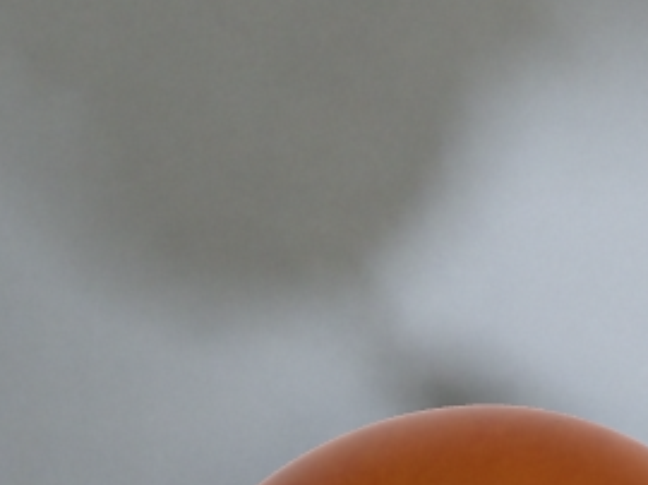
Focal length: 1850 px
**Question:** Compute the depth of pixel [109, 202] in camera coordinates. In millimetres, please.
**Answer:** 174

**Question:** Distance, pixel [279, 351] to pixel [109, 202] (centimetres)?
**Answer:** 2.1

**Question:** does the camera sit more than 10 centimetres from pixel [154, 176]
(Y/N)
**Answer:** Y.

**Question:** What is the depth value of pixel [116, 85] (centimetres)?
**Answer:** 17.3

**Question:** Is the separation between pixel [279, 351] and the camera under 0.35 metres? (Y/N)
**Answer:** Y.

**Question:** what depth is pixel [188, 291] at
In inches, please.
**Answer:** 6.9

